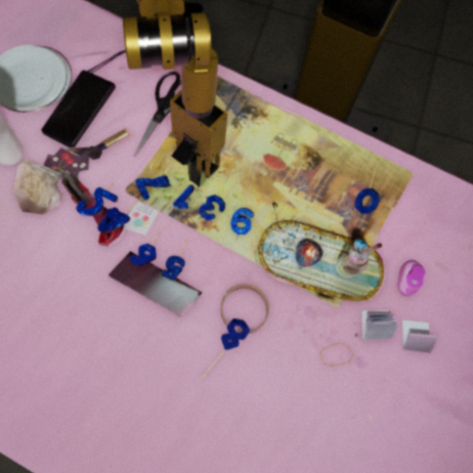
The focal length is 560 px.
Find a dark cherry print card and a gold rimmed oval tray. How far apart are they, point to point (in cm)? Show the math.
Dark cherry print card: at (73, 156), depth ≈ 111.4 cm
Gold rimmed oval tray: at (326, 278), depth ≈ 104.2 cm
Gap in the image plane ≈ 54.6 cm
Depth gap = 111.4 − 104.2 = 7.2 cm
Total distance = √(gap in the image plane² + depth gap²) = √(54.6² + 7.2²) = 55.1 cm
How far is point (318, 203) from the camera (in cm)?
110.1
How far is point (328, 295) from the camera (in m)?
1.028
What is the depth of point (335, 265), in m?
1.051
